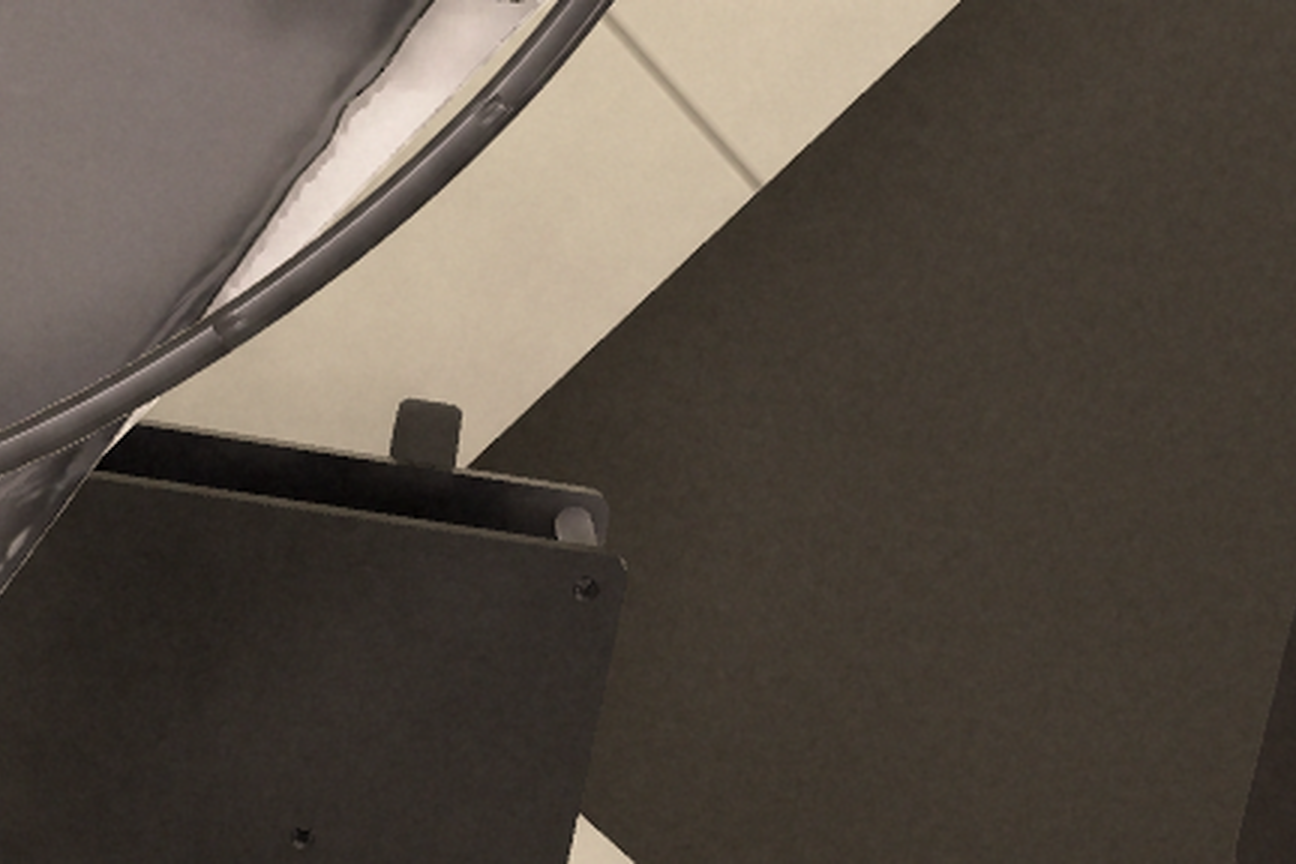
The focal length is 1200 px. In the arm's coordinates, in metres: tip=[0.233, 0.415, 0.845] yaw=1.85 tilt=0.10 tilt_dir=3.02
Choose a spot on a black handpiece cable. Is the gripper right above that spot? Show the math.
Black handpiece cable: pixel (376, 220)
Going straight down, the gripper lands at: (493, 131)
Error right in the picture ≈ -0.018 m
Error up in the picture ≈ 0.014 m (as if seen from straight overhead; perspective puts the point's pixel below the landing spot)
Picture right, in the arm's axes = (cos(yaw), sin(yaw)) = (cos(1.85), sin(1.85)) = (-0.276, 0.961)
Picture up, in the arm's axes = (-sin(yaw), cos(yaw)) = (-0.961, -0.276)
Move = error right × picture right + error up × picture up = -0.018 × (-0.276, 0.961) + 0.014 × (-0.961, -0.276) = (-0.008, -0.021) m
Target = tip + move = (0.233, 0.415) + (-0.008, -0.021) = (0.225, 0.394) m
Distance to move = √((-0.008)² + (-0.021)²) = 0.022 m
Lined up (within 0.02 m)? 0.022 ≥ 0.02, so no
